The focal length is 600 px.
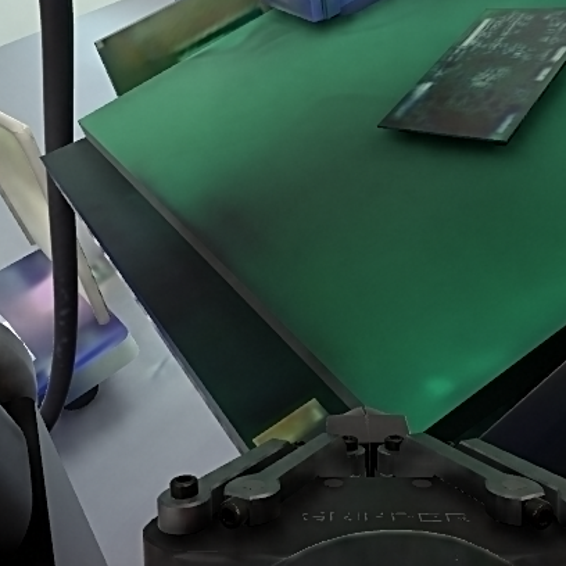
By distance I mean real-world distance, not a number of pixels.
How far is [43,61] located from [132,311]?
127.2 centimetres

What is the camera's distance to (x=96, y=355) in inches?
57.14

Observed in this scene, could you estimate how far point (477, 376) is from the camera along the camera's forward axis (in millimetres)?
269

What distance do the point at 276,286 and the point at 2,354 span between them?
0.198 metres

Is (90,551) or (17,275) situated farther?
(17,275)

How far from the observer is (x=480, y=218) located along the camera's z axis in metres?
0.347

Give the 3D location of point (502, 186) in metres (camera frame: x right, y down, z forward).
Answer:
(0.137, -0.060, 0.361)

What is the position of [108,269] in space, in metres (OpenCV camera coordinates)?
(-0.591, -0.044, 2.096)

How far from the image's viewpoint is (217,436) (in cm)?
141.2

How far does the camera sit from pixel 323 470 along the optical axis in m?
0.139

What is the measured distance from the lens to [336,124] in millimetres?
482

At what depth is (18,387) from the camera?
42.7cm

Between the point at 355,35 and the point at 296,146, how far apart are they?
0.189 metres

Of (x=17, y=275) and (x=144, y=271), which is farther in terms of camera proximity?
(x=17, y=275)

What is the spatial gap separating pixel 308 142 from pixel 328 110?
0.047 meters

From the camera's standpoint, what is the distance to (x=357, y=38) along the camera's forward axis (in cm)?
58.7
